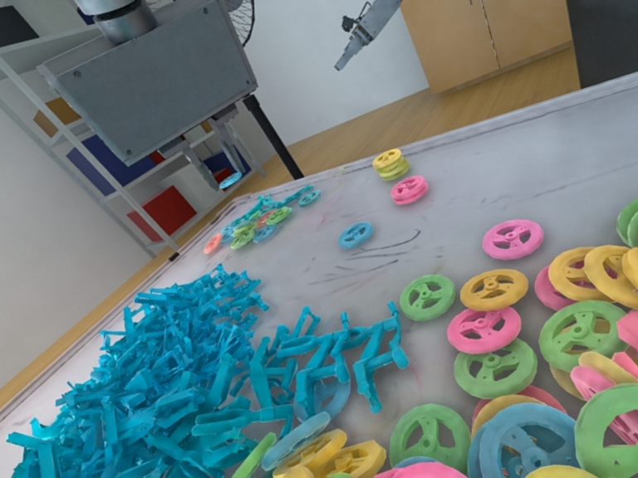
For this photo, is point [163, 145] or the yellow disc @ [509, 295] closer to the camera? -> yellow disc @ [509, 295]
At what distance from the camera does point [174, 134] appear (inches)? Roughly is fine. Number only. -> 14
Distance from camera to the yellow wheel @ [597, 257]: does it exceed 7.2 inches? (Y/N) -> N.
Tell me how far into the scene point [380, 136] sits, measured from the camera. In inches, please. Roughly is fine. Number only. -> 88
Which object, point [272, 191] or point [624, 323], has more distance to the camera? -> point [272, 191]
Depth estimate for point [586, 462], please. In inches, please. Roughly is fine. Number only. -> 3
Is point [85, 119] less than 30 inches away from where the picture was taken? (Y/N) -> Y.
